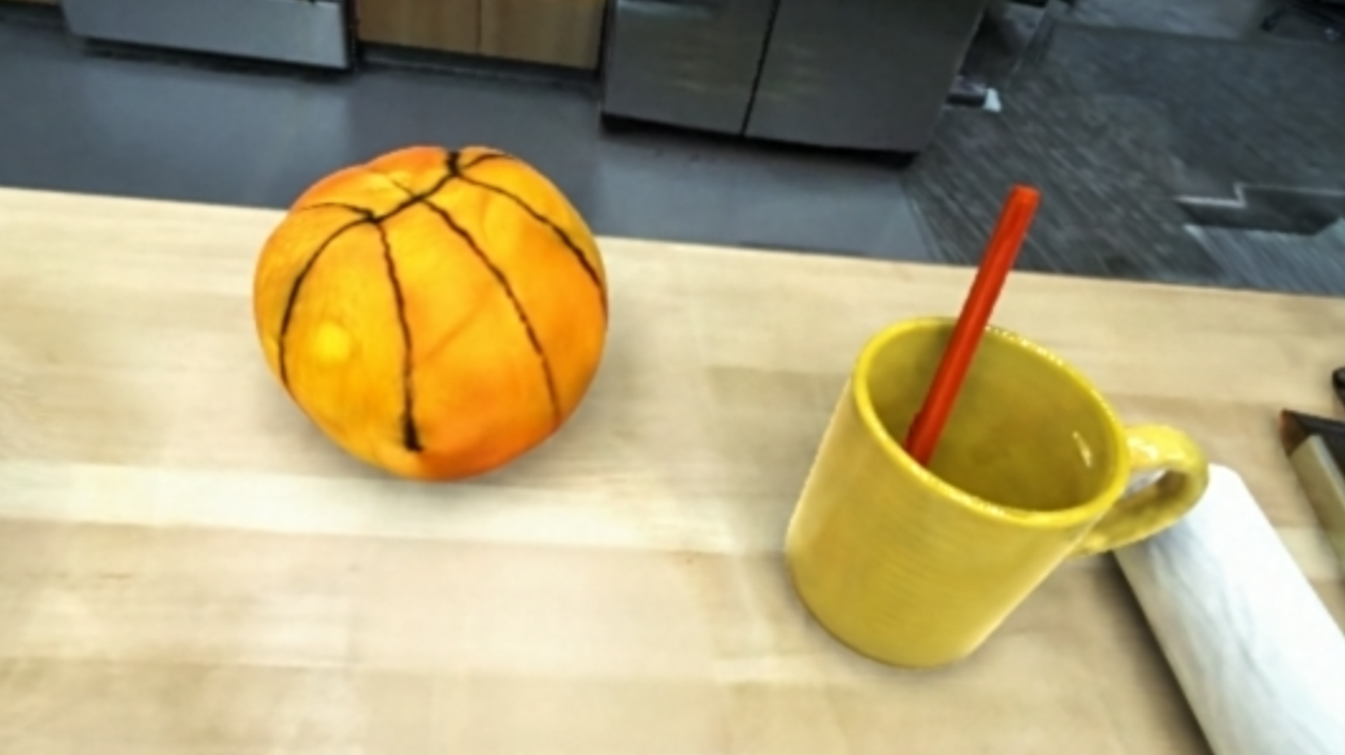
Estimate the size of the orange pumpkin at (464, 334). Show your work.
Real size ≈ 12.7 cm
Endpoints: (315, 185), (558, 427)
Apparent size = √((558 - 315)² + (427 - 185)²) = 343 px
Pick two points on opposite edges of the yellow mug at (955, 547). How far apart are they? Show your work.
Real size ≈ 12.3 cm
Endpoints: (884, 664), (1068, 364)
Apparent size = √((1068 - 884)² + (664 - 364)²) = 352 px
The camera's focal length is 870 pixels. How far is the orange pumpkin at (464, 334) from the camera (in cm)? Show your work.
Depth = focal length × real size / apparent size = 870 × 12.7 / 343 = 32.2 cm
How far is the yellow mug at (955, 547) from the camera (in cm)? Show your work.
Depth = focal length × real size / apparent size = 870 × 12.3 / 352 = 30.4 cm
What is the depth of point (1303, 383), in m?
0.464
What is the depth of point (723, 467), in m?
0.377
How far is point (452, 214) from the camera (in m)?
0.304
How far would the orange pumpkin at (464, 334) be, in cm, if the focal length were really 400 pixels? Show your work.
Depth = focal length × real size / apparent size = 400 × 12.7 / 343 = 14.8 cm
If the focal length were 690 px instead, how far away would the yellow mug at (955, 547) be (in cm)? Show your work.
Depth = focal length × real size / apparent size = 690 × 12.3 / 352 = 24.1 cm
